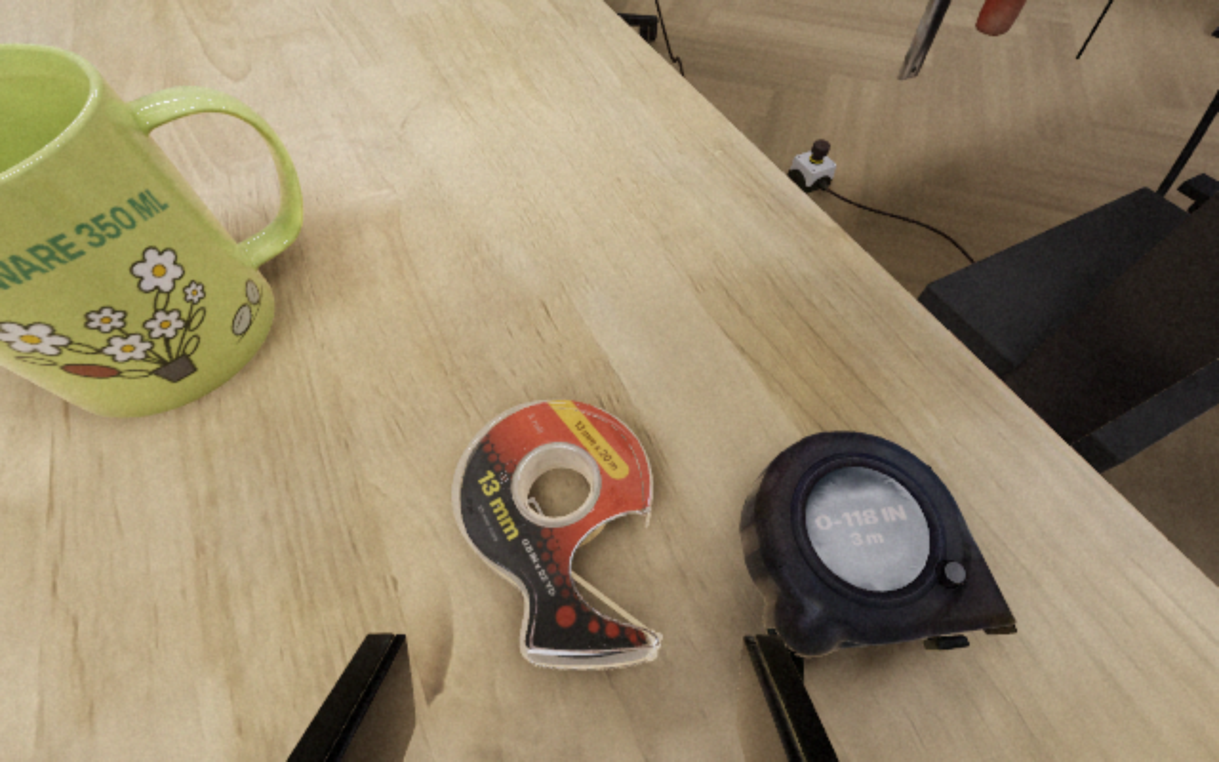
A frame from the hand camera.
Planning a pinch grasp on the black tape measure at (854,545): how wide is it?
Answer:
about 6.1 cm
Depth reading at the green mug at (109,277)?
Answer:
about 15.9 cm
Which is farther away in this picture, the tape dispenser at (608,458) or the black tape measure at (854,545)?
Answer:
the tape dispenser
